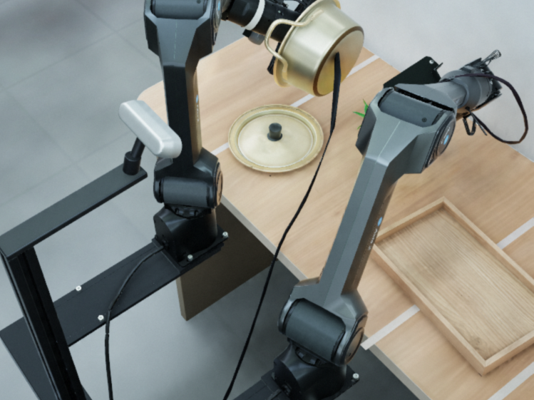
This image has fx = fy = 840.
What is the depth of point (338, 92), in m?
1.278
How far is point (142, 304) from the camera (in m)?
2.155
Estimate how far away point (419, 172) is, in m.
1.001
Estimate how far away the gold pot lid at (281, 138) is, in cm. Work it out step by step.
True span ≈ 17.0 cm
Edges: (227, 138), (323, 138)
Apparent span = 323 - 227 = 96 px
Distance = focal length · true span / apparent span = 840 · 17.0 / 96 = 148.8 cm
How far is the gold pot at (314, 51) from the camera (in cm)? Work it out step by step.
True span ≈ 15.4 cm
Edges: (273, 71), (362, 27)
Apparent span = √((362 - 273)² + (71 - 27)²) = 99 px
Distance = focal length · true span / apparent span = 840 · 15.4 / 99 = 130.7 cm
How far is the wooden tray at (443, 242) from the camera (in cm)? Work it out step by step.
True span ≈ 26.2 cm
Edges: (405, 217), (526, 348)
Apparent span = √((526 - 405)² + (348 - 217)²) = 178 px
Distance = focal length · true span / apparent span = 840 · 26.2 / 178 = 123.6 cm
